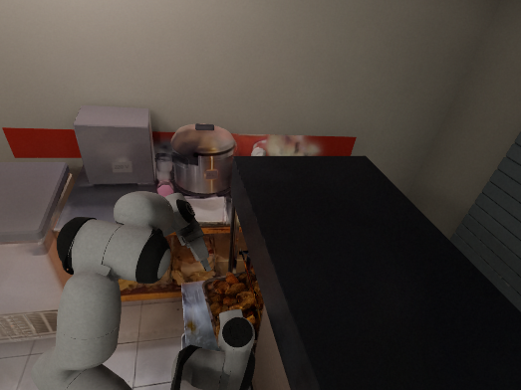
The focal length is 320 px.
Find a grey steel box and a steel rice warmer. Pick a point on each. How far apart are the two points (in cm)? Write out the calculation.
Grey steel box: at (121, 147), depth ≈ 183.2 cm
Steel rice warmer: at (209, 142), depth ≈ 183.1 cm
Difference in the image plane ≈ 51.2 cm
Depth difference = 183.2 - 183.1 = 0.1 cm
Distance = sqrt(difference in the image plane^2 + depth difference^2) = sqrt(51.2^2 + 0.1^2) = 51.2 cm
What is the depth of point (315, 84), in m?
2.232
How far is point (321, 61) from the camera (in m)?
2.140
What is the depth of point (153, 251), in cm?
63.5
